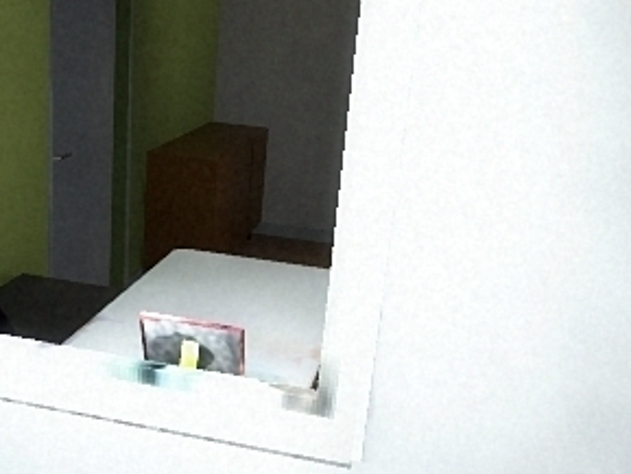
The real-world distance between the point at x=560, y=53 and the point at x=287, y=472 is approximately 2.4 feet.
The camera's distance to the point at x=594, y=204 comes out to 4.0 feet.
The distance from the camera to the point at x=287, y=472 is 4.6 feet.
